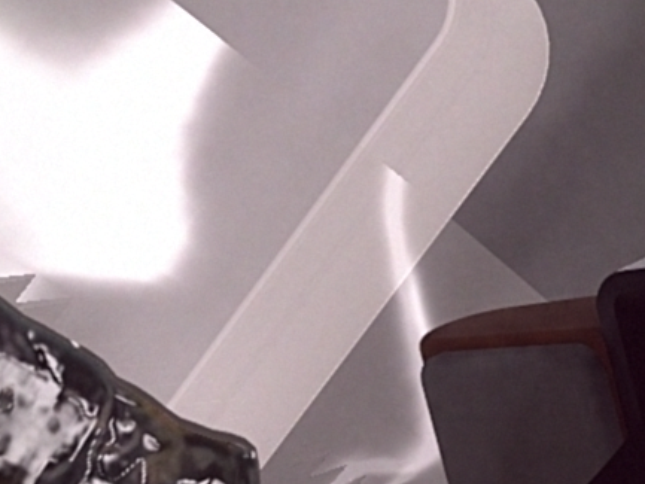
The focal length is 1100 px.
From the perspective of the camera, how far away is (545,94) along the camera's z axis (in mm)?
285

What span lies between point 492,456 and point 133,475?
74mm

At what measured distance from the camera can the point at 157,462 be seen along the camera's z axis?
176 millimetres

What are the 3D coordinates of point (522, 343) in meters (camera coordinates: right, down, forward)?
(0.021, 0.011, 0.116)

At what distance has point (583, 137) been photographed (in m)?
0.289

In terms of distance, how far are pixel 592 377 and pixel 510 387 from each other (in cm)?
1.0

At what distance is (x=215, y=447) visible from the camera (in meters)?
0.181

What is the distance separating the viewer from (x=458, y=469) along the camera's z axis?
0.406 ft

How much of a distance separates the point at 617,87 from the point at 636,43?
0.012 m

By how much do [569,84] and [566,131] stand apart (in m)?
0.012

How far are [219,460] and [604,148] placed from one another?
0.509 feet

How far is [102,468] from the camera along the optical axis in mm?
171

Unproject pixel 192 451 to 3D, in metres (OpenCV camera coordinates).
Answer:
(-0.021, 0.034, 0.179)

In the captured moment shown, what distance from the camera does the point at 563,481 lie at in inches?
4.42

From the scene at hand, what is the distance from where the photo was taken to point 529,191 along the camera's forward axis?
290 mm

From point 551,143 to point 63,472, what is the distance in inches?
6.61

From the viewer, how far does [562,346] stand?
4.37 inches

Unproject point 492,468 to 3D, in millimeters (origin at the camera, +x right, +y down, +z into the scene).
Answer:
(19, 25, 120)
